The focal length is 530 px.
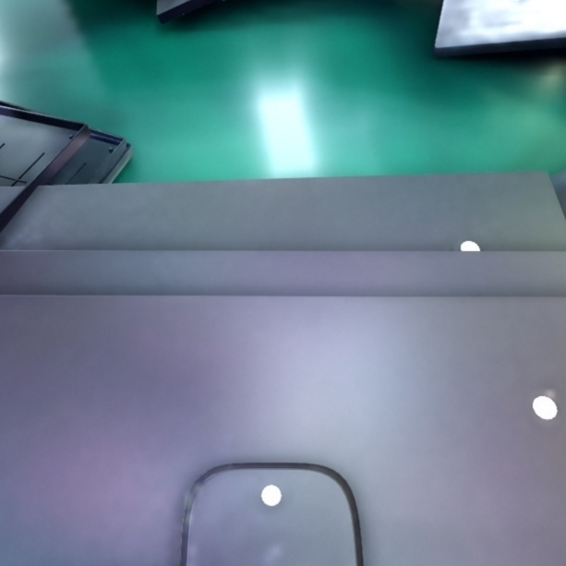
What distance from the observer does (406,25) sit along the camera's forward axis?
0.505 meters

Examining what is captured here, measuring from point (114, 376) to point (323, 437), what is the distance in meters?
0.100

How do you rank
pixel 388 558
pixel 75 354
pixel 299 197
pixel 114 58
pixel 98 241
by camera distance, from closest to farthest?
pixel 388 558
pixel 75 354
pixel 98 241
pixel 299 197
pixel 114 58

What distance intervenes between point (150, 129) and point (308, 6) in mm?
224

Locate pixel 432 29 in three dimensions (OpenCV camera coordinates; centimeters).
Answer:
(13.6, -23.2, 50.1)

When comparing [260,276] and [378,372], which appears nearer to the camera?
[378,372]

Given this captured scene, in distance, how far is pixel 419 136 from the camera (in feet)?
1.359

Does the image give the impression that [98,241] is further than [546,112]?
No

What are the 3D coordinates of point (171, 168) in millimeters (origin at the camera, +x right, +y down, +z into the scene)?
(-83, -85, 393)

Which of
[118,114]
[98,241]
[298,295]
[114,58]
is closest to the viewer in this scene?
[298,295]

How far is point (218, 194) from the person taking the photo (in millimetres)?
326

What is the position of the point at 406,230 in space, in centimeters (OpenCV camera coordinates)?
(7.2, -3.1, 31.7)

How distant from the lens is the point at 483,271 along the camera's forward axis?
0.962 ft

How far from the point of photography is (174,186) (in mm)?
328

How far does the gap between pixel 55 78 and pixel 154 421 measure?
0.357 meters

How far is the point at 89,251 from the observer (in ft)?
0.957

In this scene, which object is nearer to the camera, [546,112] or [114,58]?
[546,112]

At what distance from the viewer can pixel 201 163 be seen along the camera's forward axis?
396 mm

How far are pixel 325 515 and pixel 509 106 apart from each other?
14.17 inches

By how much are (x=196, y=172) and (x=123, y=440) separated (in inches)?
8.71

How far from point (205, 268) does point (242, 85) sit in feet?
0.748

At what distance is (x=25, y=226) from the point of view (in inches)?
12.19

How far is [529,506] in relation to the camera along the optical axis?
0.742 feet
